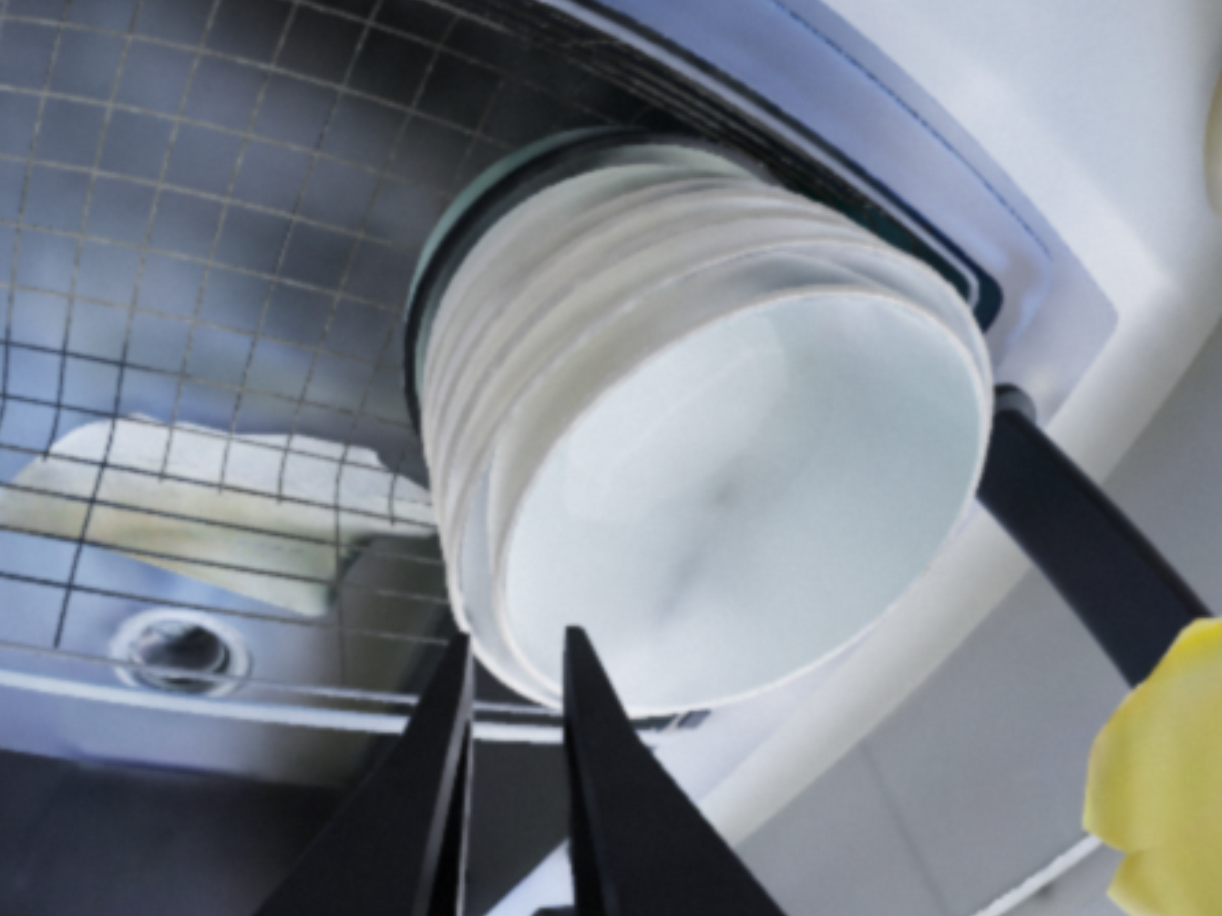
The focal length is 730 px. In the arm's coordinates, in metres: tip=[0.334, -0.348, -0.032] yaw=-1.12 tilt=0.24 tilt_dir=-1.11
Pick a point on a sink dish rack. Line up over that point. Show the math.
Sink dish rack: at (939, 184)
Spot straight below the gripper: (506, 612)
Gap right in the image ≈ 0.118 m
Gap up in the image ≈ 0.074 m
Image right, in the arm's axes = (cos(yaw), sin(yaw)) = (cos(-1.12), sin(-1.12)) = (0.436, -0.900)
Image up, in the arm's axes = (-sin(yaw), cos(yaw)) = (0.900, 0.436)
Move = gap right × image right + gap up × image up = 0.118 × (0.436, -0.900) + 0.074 × (0.900, 0.436) = (0.118, -0.074) m
New position = tip + move = (0.334, -0.348) + (0.118, -0.074) = (0.452, -0.422) m
Distance to move = √(0.118² + (-0.074)²) = 0.139 m
Lined up before moving (within 0.02 m)? 0.139 ≥ 0.02, so no
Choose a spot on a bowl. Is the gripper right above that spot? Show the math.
Bowl: at (649, 179)
Spot straight below the gripper: (506, 612)
Gap right in the image ≈ 0.044 m
Gap up in the image ≈ 0.069 m
Image right, in the arm's axes = (cos(yaw), sin(yaw)) = (cos(-1.12), sin(-1.12)) = (0.436, -0.900)
Image up, in the arm's axes = (-sin(yaw), cos(yaw)) = (0.900, 0.436)
Move = gap right × image right + gap up × image up = 0.044 × (0.436, -0.900) + 0.069 × (0.900, 0.436) = (0.081, -0.010) m
New position = tip + move = (0.334, -0.348) + (0.081, -0.010) = (0.415, -0.358) m
Distance to move = √(0.081² + (-0.010)²) = 0.082 m
Lined up (within 0.02 m)? 0.082 ≥ 0.02, so no
